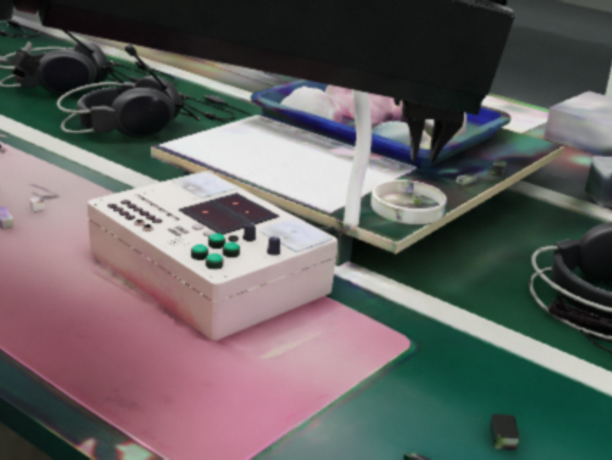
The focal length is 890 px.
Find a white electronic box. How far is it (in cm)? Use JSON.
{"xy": [219, 265], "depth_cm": 90.8}
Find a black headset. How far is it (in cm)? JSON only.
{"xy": [144, 108], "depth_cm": 139.8}
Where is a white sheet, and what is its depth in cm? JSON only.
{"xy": [272, 151], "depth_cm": 124.8}
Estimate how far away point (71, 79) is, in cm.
156.2
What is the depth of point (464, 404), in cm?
86.1
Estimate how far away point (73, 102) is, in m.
1.561
